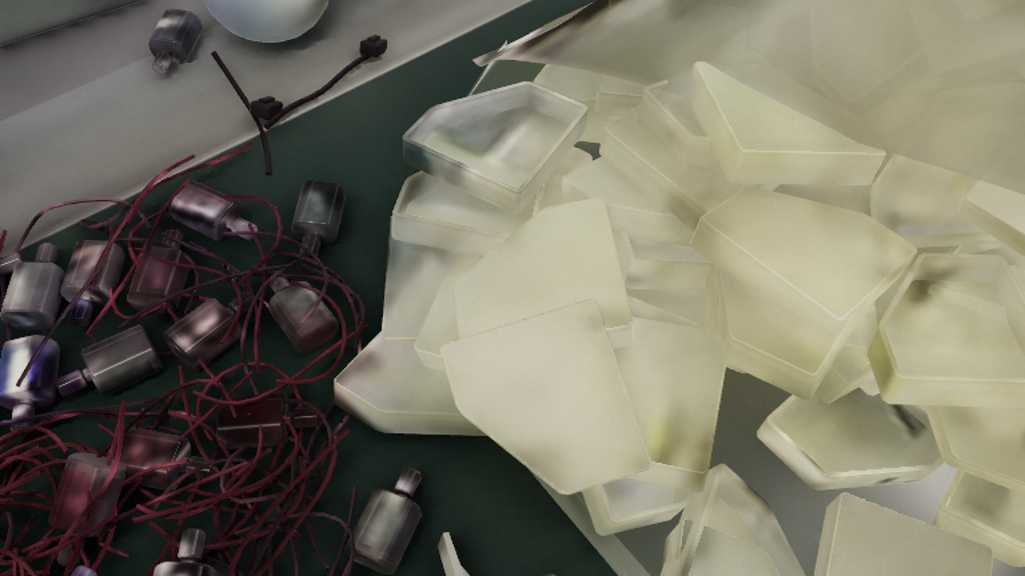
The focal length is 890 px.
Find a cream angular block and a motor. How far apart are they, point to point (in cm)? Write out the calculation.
Cream angular block: pixel (582, 404), depth ≈ 23.2 cm
Motor: pixel (371, 534), depth ≈ 24.2 cm
Difference across the image ≈ 6.7 cm
Depth difference = 24.2 − 23.2 = 1.0 cm
Distance = √(difference across the image² + depth difference²) = √(6.7² + 1.0²) = 6.8 cm
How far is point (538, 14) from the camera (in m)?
0.386
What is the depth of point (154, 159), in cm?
32.4
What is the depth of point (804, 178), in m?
0.251
